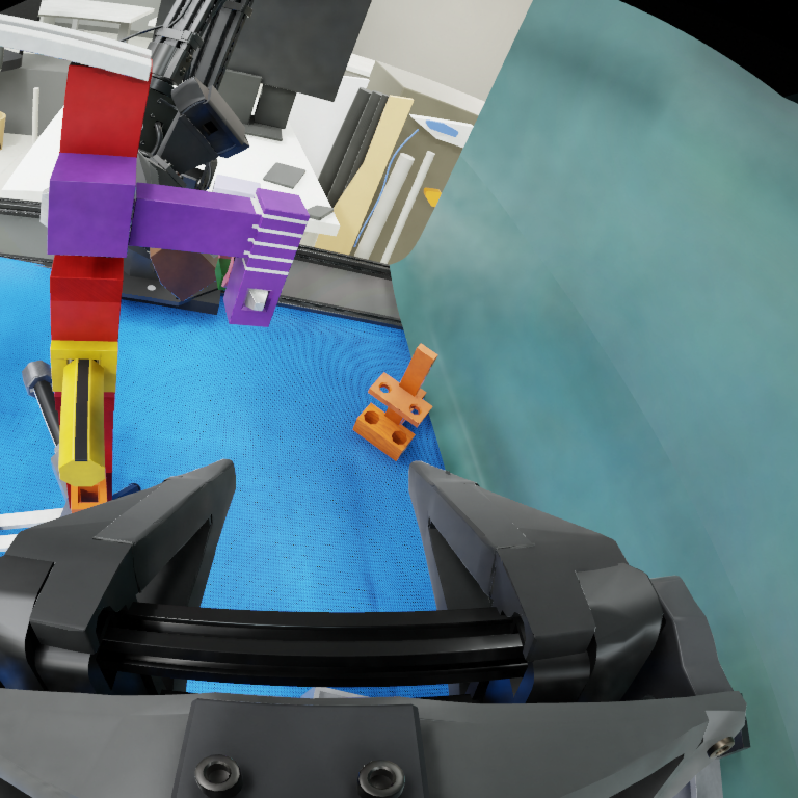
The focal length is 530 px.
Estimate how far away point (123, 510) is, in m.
0.108
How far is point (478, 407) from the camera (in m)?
0.618
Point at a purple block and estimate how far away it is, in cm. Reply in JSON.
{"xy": [254, 245], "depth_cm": 19.6}
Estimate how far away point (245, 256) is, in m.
0.201
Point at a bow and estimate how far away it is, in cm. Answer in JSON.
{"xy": [87, 318], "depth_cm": 20.6}
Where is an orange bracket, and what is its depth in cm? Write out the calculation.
Pixel: (397, 398)
Edges: (376, 380), (426, 414)
Size in pixels = sqrt((426 - 376)^2 + (414 - 380)^2) = 60 px
Real size: about 6.2 cm
Distance = focal length * real size / size in pixels = 530 * 6.2 / 60 = 54.8 cm
